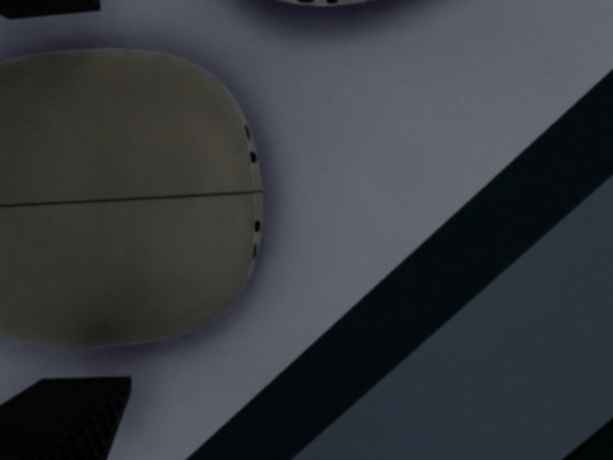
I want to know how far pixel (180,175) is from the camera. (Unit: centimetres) I'd say 17.4 cm.
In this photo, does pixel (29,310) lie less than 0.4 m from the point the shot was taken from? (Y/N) Y
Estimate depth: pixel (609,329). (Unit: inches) 7.4 in, roughly.
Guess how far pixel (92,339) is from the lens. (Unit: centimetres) 19.0 cm or so.
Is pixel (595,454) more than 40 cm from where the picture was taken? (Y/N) N
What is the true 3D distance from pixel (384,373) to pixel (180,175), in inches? My estimate is 3.5 in.
